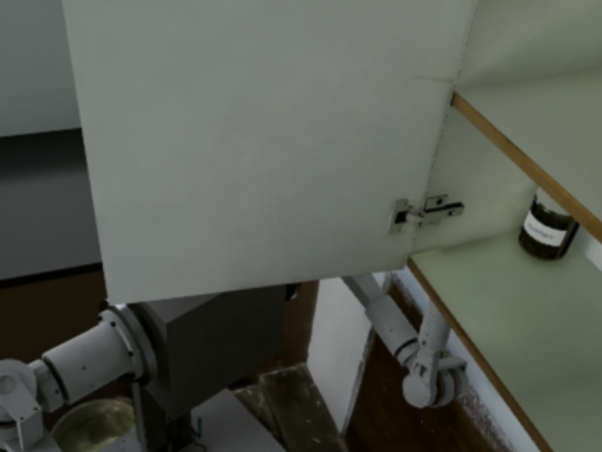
How far apart, point to point, are the surface at (91, 155) and the rosemary jar at pixel (535, 231)?
Answer:
65.9cm.
For the rosemary jar at pixel (535, 231) and the surface at (91, 155), which is farther from the camera?
Answer:
The rosemary jar at pixel (535, 231).
What is the true 3D distance from the surface at (184, 372) to the surface at (170, 344)?
Answer:
9.7cm.
the camera and the surface at (299, 253) more than 59cm apart? True or false?
Answer:
True.
What's the z-distance of the surface at (184, 372) from the camera?
Answer:
112.0cm.
Is the surface at (132, 227) farther from the camera than the surface at (180, 438), or is it the other way around?
Answer:
The surface at (180, 438).
please estimate depth for the surface at (170, 344)
Answer:
104.7cm.
Roughly how far is the surface at (180, 438) from the surface at (299, 253) in the actual scene?
Answer:
109.2cm.
